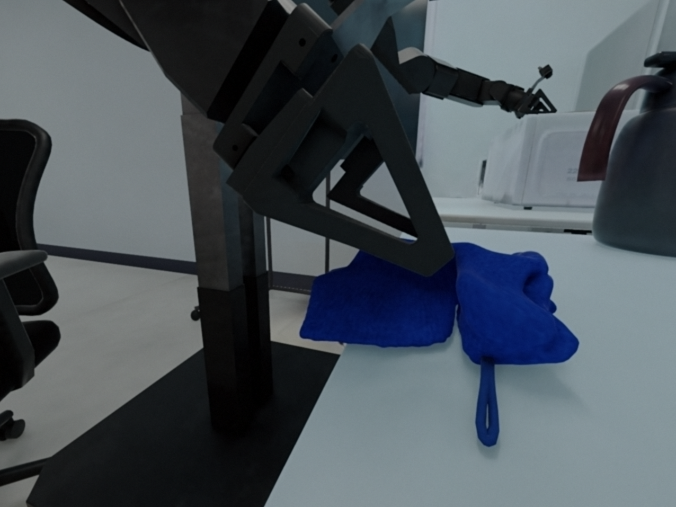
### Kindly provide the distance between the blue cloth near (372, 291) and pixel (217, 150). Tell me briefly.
Looks like 103 mm.

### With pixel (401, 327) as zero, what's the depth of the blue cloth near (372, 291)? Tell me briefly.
By about 23 mm.

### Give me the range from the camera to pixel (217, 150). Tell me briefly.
Around 114 mm.

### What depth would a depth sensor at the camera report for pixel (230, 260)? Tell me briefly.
540 mm or so.

